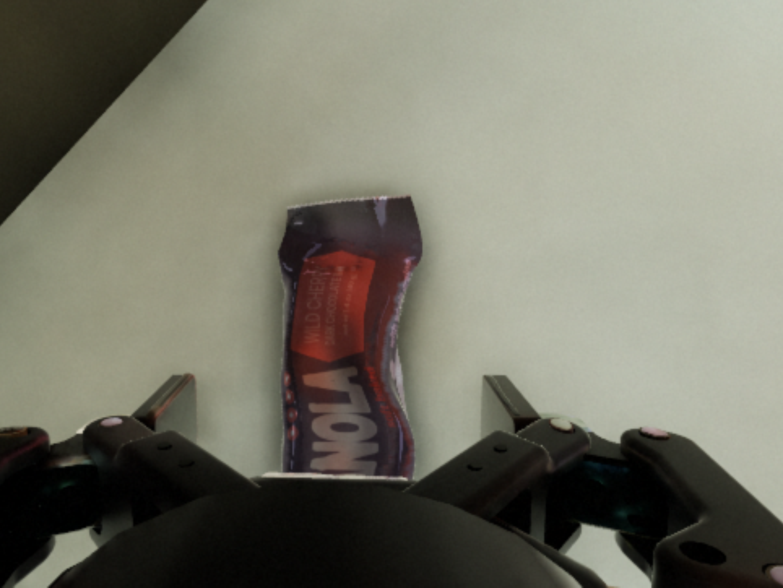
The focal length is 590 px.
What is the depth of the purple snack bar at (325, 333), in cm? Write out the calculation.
Actual span ≈ 4.0 cm
Edge pixels: (282, 332), (397, 335)
Apparent span = √((397 − 282)² + (335 − 332)²) = 115 px
Depth = focal length × actual span / apparent span = 590 × 4.0 / 115 = 20.5 cm
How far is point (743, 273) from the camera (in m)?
0.231
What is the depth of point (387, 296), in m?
0.210
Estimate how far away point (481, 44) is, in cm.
28.1
